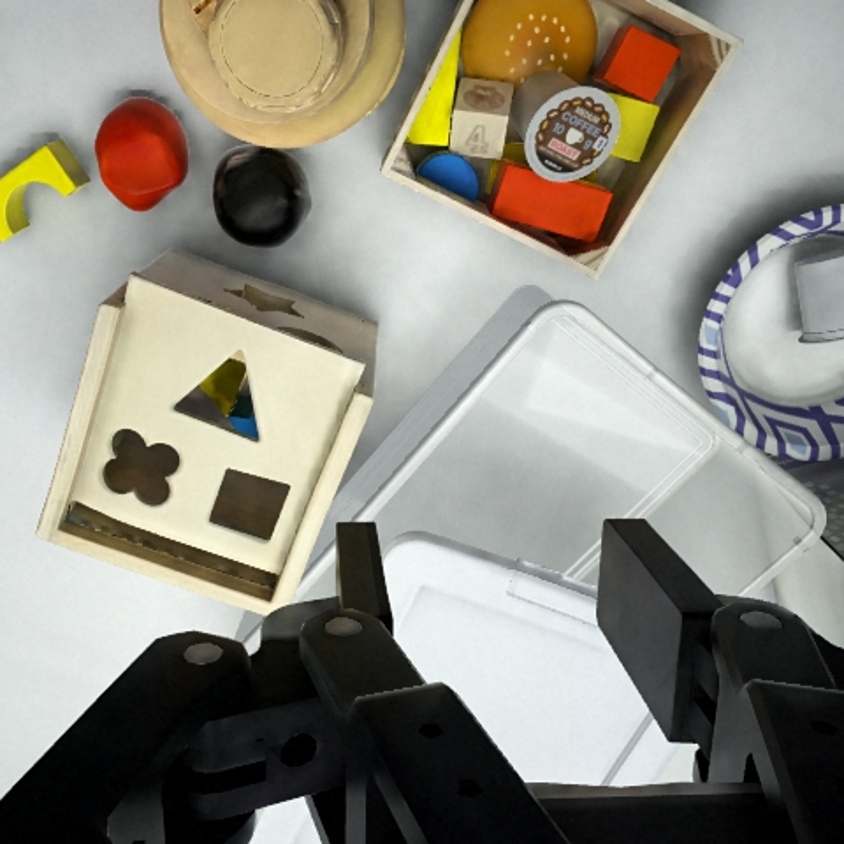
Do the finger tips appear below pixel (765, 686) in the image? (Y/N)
N
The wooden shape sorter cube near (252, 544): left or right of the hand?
left
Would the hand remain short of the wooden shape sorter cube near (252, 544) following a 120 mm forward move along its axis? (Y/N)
Y
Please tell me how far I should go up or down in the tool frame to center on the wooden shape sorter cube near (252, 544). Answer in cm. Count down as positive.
12.6
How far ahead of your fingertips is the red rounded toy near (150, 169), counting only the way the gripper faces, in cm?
36.7
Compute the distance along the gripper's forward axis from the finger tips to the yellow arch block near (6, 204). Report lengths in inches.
15.3
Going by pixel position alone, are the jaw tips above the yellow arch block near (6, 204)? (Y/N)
N
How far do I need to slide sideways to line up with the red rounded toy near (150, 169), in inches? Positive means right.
-4.8
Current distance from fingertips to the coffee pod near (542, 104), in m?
0.348
